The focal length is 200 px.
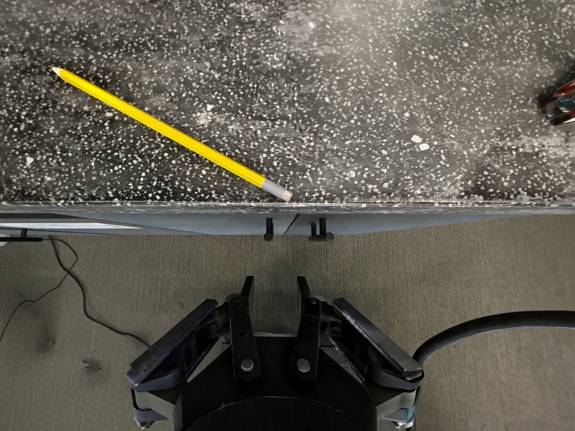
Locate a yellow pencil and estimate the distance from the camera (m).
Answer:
(251,176), 0.122 m

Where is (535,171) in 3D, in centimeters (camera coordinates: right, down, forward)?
(15.9, -2.8, 14.1)

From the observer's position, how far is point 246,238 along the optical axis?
970 millimetres

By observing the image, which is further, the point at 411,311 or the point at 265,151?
the point at 411,311

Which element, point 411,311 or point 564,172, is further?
point 411,311

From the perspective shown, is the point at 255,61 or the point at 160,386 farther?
the point at 255,61

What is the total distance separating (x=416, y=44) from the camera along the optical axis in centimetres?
14.9

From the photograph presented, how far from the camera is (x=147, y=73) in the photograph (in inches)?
5.33

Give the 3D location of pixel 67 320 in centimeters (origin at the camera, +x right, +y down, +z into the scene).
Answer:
(-104.2, 49.6, 87.3)

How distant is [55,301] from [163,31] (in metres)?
1.37

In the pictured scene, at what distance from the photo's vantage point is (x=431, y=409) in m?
0.93

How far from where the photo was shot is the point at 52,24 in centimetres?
13.6

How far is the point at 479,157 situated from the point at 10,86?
0.33 meters

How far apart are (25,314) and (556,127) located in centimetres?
168.2

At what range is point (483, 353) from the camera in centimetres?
97.0

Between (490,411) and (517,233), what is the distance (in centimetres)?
81.6

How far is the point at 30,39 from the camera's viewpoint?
134 millimetres

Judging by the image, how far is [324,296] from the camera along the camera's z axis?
95.8cm
